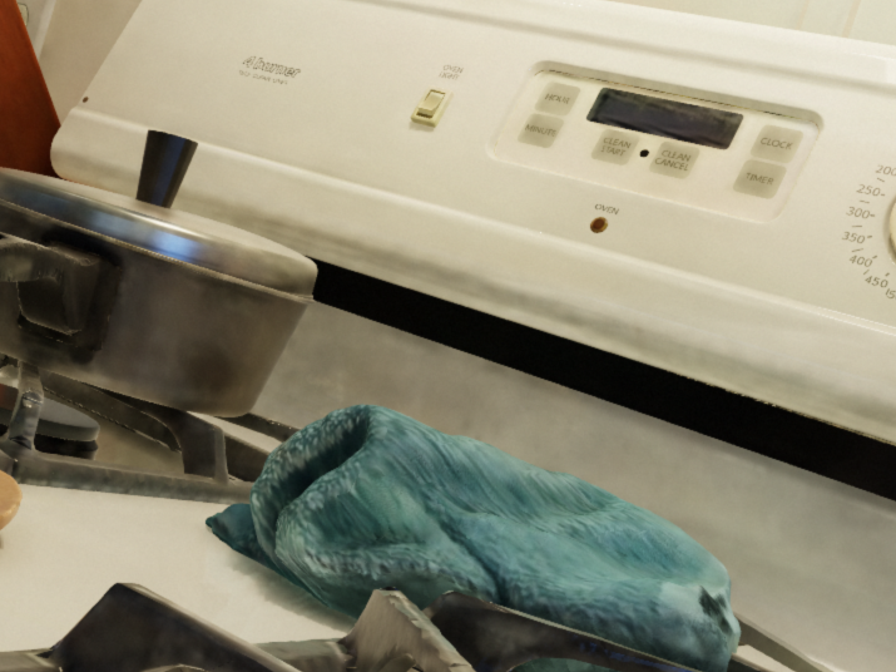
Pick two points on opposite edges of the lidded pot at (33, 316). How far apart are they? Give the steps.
True size ~ 5.8 cm
Opposite edges: (87, 383), (134, 245)
Size in pixels = sqrt((134 - 87)**2 + (383 - 245)**2) = 146 px
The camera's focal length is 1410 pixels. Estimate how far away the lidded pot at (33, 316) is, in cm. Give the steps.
Distance = focal length * true size / size in pixels = 1410 * 5.8 / 146 = 56.0 cm
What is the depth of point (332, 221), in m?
0.694
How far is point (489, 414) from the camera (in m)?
0.684
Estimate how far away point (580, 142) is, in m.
0.657
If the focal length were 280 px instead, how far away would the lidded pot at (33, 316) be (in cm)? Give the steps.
Distance = focal length * true size / size in pixels = 280 * 5.8 / 146 = 11.1 cm
